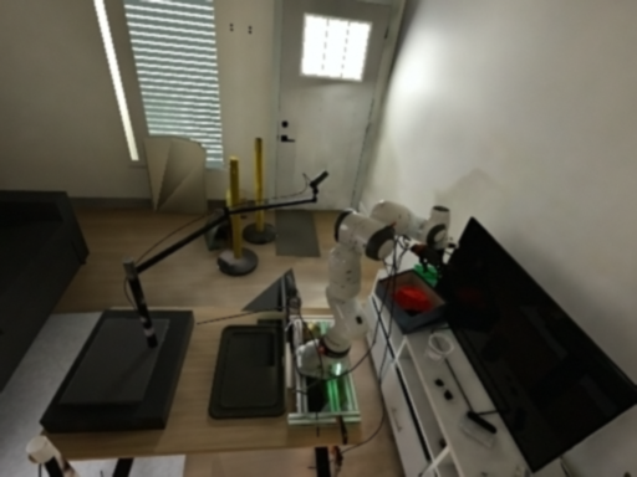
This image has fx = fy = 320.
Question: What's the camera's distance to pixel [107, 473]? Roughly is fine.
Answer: About 1.6 m

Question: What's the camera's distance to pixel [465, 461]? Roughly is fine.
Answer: About 1.3 m

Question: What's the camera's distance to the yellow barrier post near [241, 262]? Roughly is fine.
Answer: About 2.9 m

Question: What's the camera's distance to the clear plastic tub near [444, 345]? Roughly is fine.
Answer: About 1.6 m

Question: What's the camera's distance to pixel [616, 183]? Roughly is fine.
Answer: About 1.2 m

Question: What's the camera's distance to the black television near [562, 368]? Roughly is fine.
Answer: About 1.1 m

